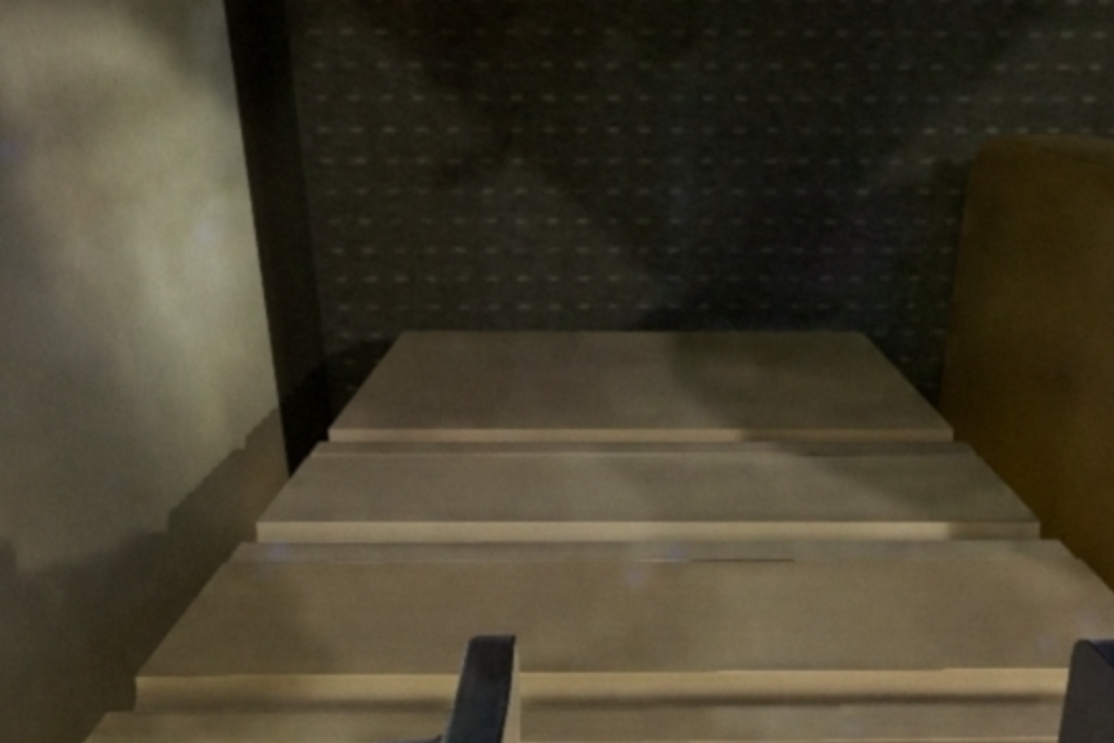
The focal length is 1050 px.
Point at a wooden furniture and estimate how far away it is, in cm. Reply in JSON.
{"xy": [646, 395], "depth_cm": 71.0}
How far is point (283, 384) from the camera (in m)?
0.86
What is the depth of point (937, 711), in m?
0.36
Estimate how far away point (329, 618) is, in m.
0.42
